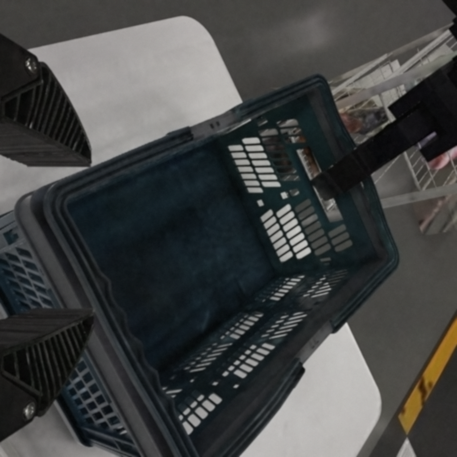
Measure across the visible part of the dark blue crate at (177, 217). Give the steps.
Actual span ≈ 20.2 cm
Edges: (143, 144), (264, 427)
Apparent span = √((264 − 143)² + (427 − 144)²) = 308 px
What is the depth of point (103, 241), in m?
0.440
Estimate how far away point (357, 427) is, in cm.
64.3
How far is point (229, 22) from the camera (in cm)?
173.5
